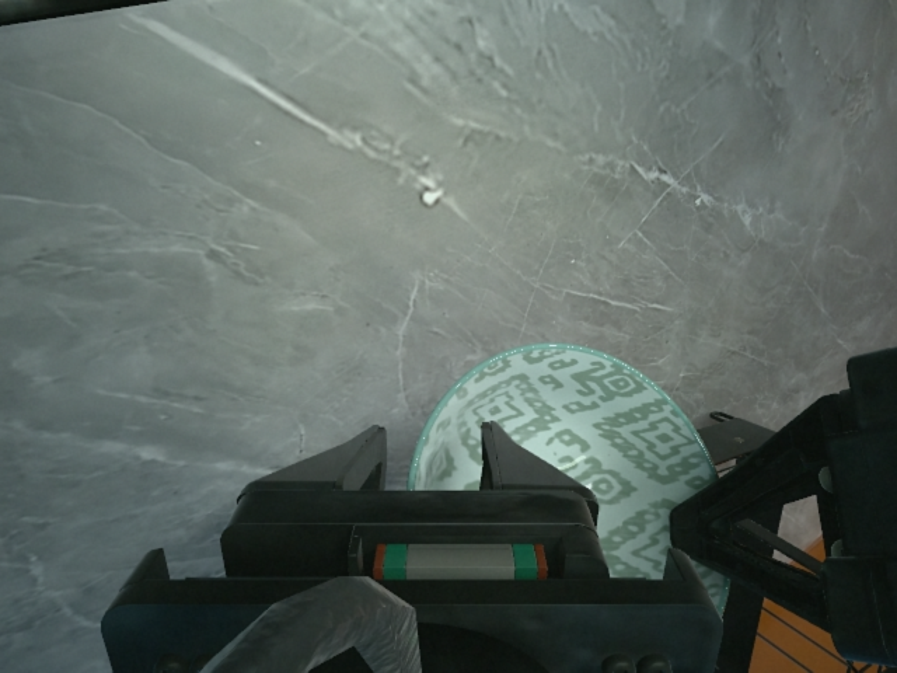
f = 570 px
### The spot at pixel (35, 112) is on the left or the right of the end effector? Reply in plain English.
Left.

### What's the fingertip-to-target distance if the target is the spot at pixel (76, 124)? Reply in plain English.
22.0 centimeters from the fingertips.

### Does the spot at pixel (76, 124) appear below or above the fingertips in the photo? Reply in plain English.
The spot at pixel (76, 124) appears above the fingertips in the photo.

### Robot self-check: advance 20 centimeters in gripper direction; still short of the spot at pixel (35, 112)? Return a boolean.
False

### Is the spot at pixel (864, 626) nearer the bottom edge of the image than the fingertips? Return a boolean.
True.

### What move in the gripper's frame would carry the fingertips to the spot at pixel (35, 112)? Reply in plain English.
Shift 17.6 centimeters left, 10.7 centimeters up and 10.0 centimeters forward.

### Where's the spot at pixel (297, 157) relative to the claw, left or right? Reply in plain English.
I'm going with left.

